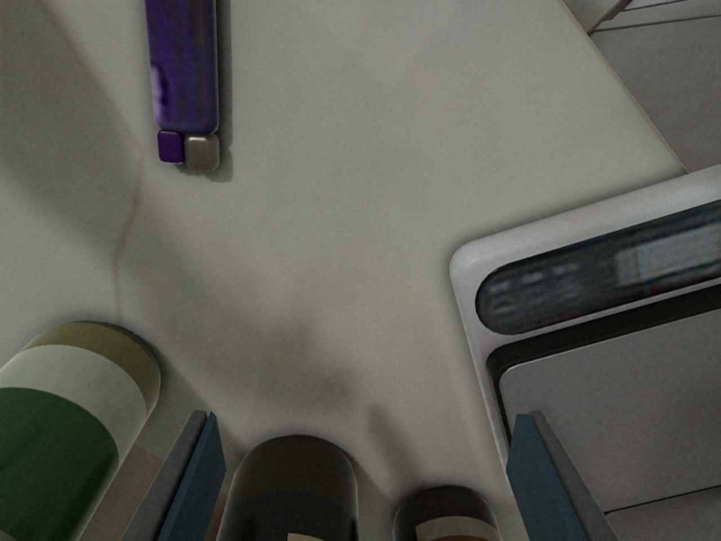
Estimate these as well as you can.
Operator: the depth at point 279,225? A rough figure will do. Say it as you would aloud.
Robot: twenty centimetres
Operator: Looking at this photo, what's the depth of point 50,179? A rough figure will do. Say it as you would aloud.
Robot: nineteen centimetres
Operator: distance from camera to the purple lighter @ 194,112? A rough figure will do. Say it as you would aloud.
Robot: seventeen centimetres
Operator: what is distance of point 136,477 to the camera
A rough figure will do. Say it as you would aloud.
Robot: twenty-four centimetres
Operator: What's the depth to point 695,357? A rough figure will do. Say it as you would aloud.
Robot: twenty centimetres
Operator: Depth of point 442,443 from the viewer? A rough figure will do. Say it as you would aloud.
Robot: twenty-six centimetres
